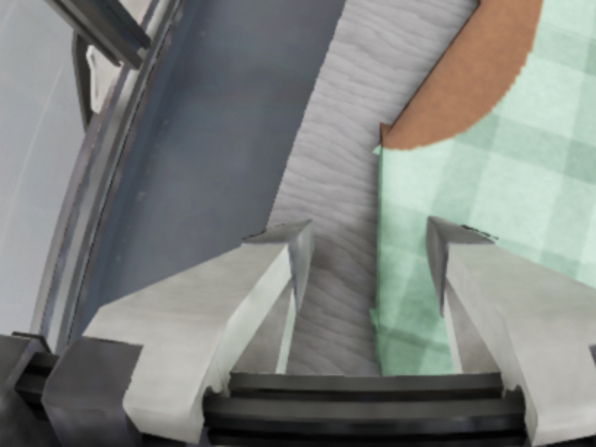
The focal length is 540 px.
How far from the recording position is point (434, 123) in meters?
0.18

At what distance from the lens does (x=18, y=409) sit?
90 mm

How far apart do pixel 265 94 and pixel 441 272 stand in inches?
7.08

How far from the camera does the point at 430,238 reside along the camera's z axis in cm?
14.8

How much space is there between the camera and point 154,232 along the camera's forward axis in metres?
0.28

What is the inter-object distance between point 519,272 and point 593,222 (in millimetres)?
82

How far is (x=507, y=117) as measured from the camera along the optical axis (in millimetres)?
173

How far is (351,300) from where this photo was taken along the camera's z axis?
178 millimetres

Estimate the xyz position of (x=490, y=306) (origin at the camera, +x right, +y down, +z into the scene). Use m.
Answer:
(0.033, 0.015, 0.090)

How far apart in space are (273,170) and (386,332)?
5.12 inches

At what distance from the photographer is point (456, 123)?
17.6 cm

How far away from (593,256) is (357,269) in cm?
8.0

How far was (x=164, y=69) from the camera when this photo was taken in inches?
11.67

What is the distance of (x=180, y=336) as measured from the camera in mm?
86

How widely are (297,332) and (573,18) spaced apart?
152 mm

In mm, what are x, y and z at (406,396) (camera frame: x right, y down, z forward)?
(17, 29, 86)

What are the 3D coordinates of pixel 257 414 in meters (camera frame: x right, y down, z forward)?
(-0.007, 0.030, 0.084)
